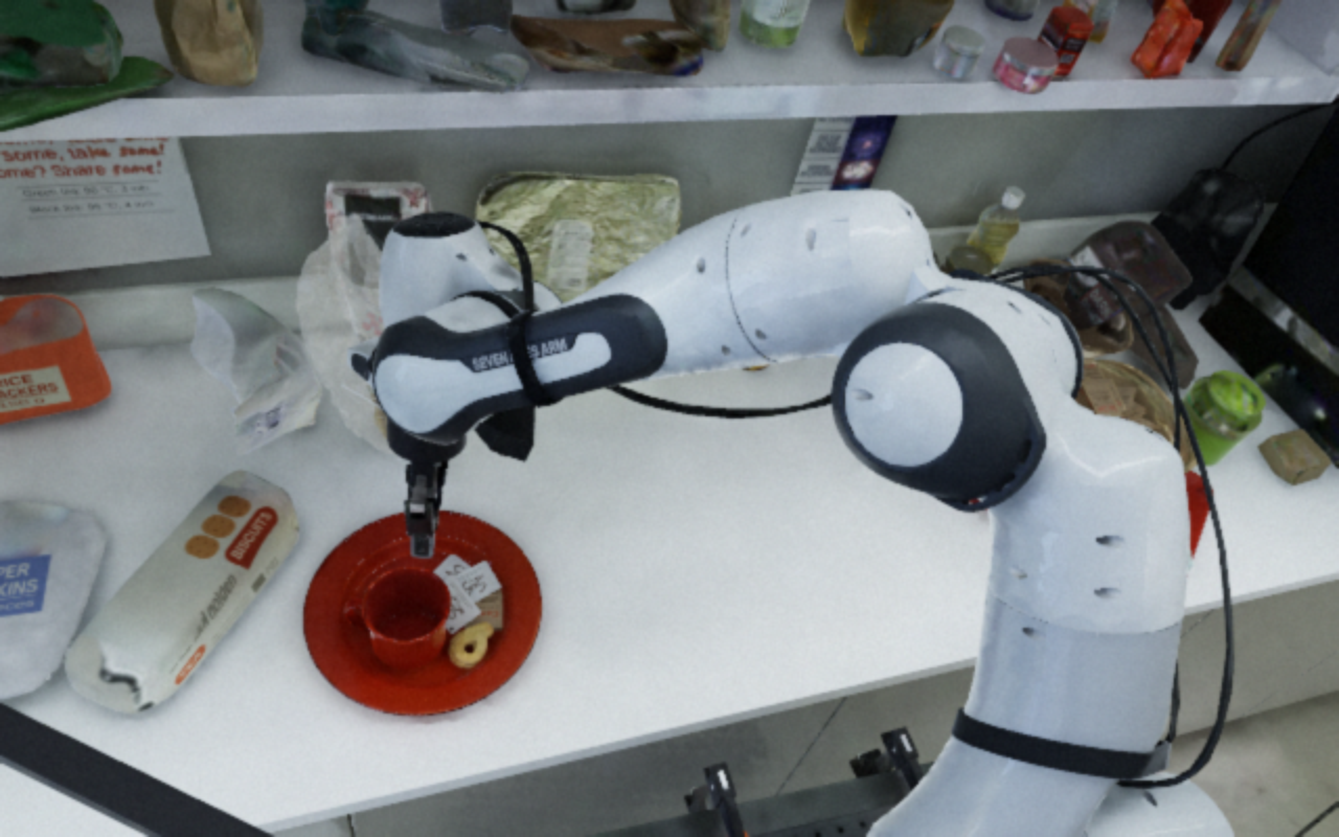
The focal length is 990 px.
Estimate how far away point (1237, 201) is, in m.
1.572
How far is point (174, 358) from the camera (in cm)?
129.6
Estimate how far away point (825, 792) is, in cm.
104.7
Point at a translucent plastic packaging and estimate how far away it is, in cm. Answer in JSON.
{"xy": [291, 392], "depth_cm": 114.9}
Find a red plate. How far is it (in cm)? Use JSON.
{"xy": [459, 532], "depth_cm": 118.1}
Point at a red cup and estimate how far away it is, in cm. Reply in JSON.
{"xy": [409, 603], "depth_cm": 111.5}
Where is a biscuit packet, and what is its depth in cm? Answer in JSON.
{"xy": [168, 632], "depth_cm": 98.7}
